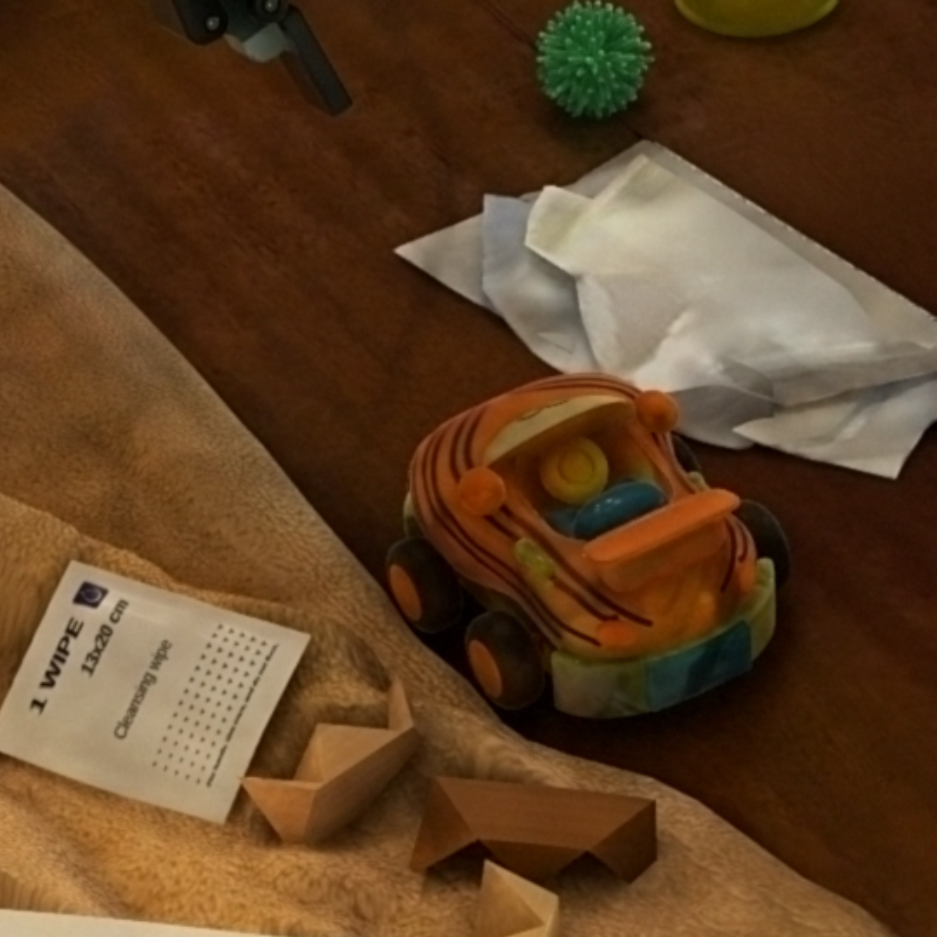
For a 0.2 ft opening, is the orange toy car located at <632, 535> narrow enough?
No.
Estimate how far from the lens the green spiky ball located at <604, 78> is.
The distance from the camera to the green spiky ball located at <604, 78> is 4.9 ft.
